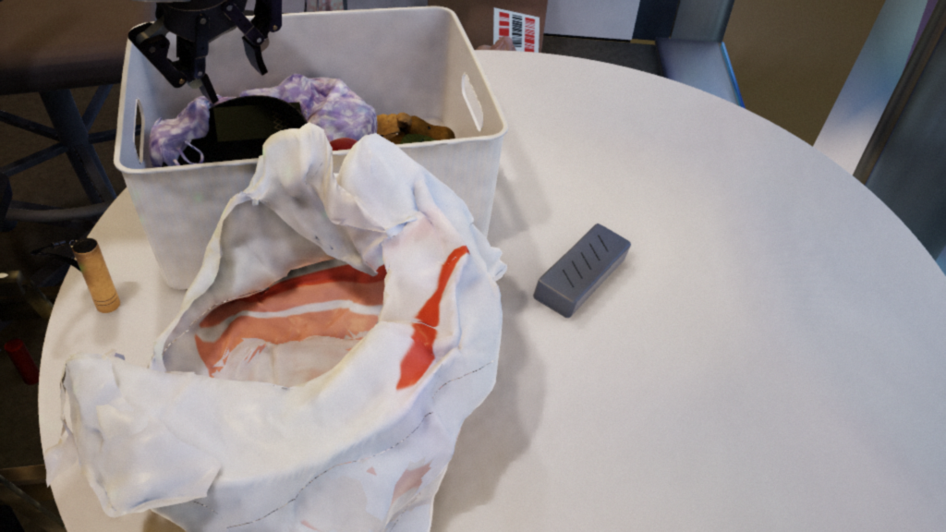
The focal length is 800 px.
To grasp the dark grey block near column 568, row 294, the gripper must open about 2.0 in.
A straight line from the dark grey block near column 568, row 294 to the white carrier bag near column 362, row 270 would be 9.1 in long.
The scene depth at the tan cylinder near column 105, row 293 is 32.1 in.
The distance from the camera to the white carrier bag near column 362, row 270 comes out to 29.3 in.
